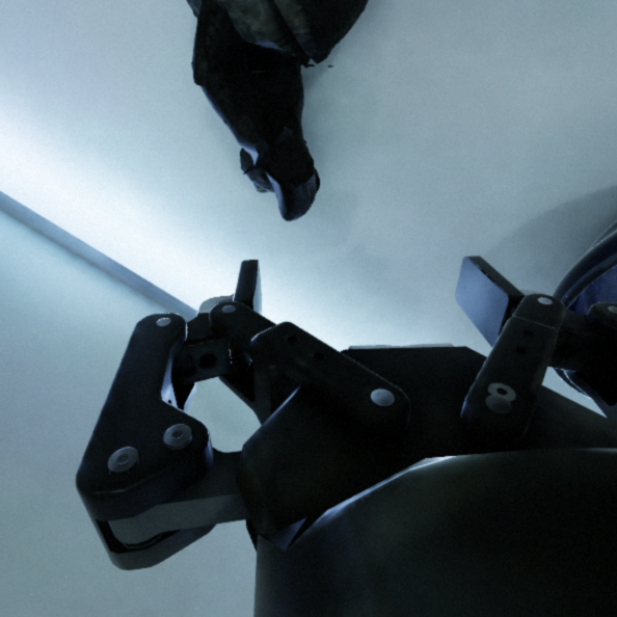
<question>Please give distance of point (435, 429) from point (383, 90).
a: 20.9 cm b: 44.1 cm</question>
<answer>a</answer>
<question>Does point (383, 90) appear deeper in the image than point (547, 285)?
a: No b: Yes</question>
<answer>a</answer>
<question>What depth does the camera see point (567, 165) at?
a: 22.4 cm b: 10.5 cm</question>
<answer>a</answer>
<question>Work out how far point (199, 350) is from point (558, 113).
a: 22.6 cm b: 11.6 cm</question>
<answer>a</answer>
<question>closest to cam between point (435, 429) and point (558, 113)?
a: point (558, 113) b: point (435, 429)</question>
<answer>b</answer>
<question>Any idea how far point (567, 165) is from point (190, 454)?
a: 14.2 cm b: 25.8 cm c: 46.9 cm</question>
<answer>b</answer>
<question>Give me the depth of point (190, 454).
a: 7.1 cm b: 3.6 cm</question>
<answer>a</answer>
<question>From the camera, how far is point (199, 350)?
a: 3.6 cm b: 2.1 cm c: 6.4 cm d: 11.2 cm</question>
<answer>d</answer>
